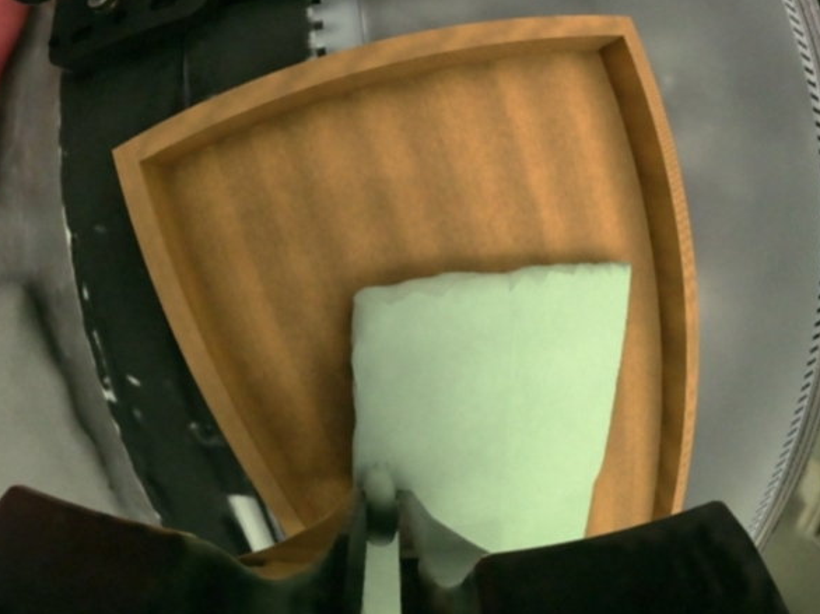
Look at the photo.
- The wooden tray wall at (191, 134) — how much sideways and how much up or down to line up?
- left 51mm, up 108mm
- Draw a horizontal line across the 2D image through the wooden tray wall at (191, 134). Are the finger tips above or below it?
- below
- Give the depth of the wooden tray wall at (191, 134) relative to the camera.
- 90mm
